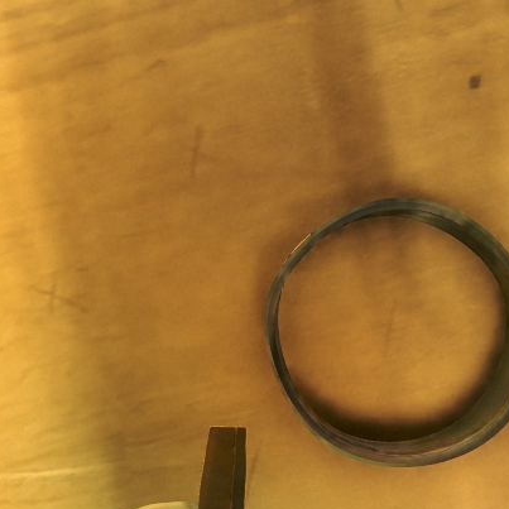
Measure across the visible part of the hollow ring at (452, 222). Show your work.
Real span ~ 8.3 cm
Edges: (327, 222), (477, 446)
Span in pixels = sqrt((477 - 327)**2 + (446 - 222)**2) = 270 px
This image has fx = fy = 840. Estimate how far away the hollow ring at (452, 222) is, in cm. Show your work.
Distance from the camera = focal length * real span / span in pixels = 840 * 8.3 / 270 = 25.8 cm
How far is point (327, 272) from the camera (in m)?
0.277
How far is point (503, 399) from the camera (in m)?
0.261
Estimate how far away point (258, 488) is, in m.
0.288
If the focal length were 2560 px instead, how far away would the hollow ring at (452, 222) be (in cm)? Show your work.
Distance from the camera = focal length * real span / span in pixels = 2560 * 8.3 / 270 = 78.7 cm
